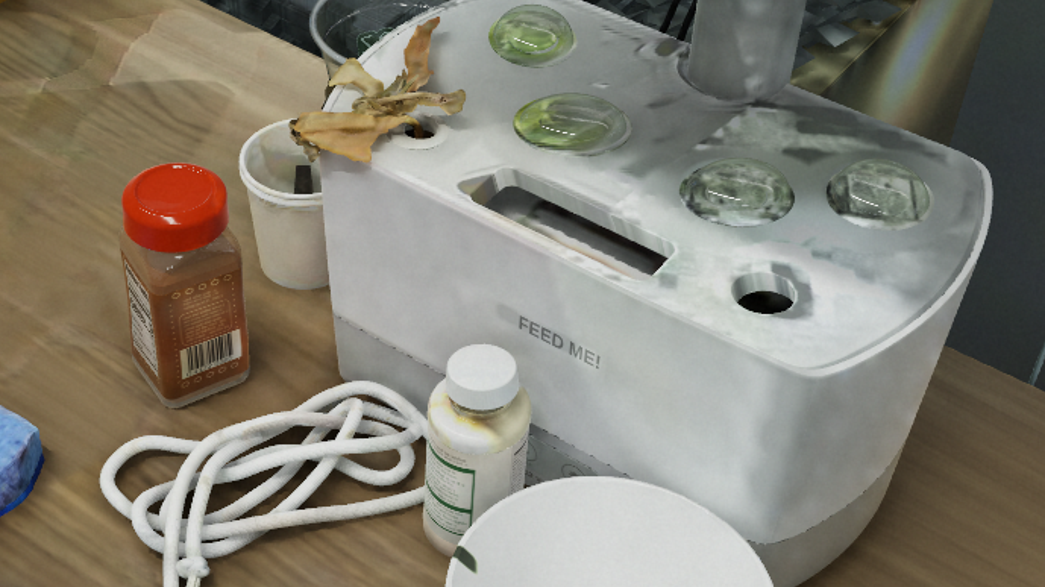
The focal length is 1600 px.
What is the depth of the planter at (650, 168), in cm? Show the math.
Actual span ≈ 26.0 cm
Endpoints: (362, 54), (949, 287)
Span in the image = sqrt((949 - 362)^2 + (287 - 54)^2) = 632 px
Depth = focal length * actual span / span in the image = 1600 * 26.0 / 632 = 65.8 cm
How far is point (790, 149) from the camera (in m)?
0.644
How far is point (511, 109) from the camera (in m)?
0.662
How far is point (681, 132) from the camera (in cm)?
65.2
